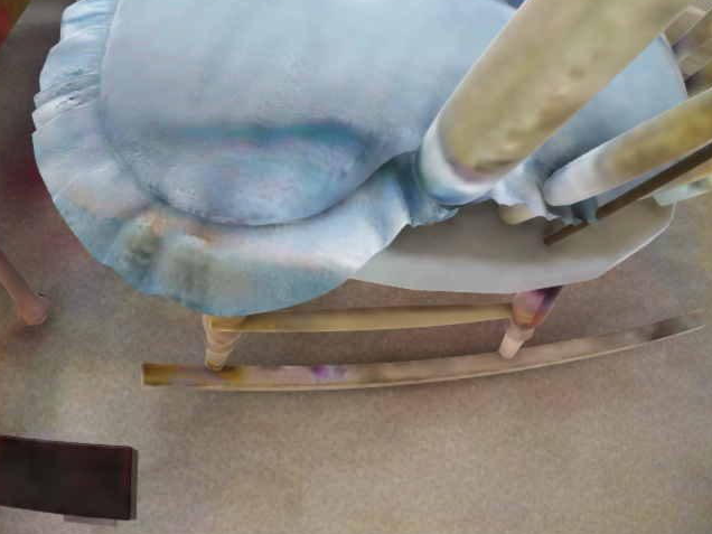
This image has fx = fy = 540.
Prompt: Depth-wise, the surface at column 693, row 467 or the surface at column 515, row 252: which comes first?
Response: The surface at column 515, row 252

Prompt: Tell me the distance between the camera and the surface at column 449, row 385.
Response: 25.9 inches

Prompt: Let me know the depth of the surface at column 692, row 76.
Response: 12.5 inches

Prompt: Judge whether the surface at column 293, row 497 lies more than 30 inches away from the camera.
Response: No

Prompt: Which has more distance from the camera: the surface at column 166, row 292 or the surface at column 334, row 11?
Response: The surface at column 334, row 11

Prompt: Tell me how far it is between the surface at column 515, row 252 and the surface at column 166, row 292.
Response: 7.1 inches

Prompt: Roughly how far is the surface at column 449, row 385 from the surface at column 334, row 11 in the actual scene?
Response: 20.4 inches

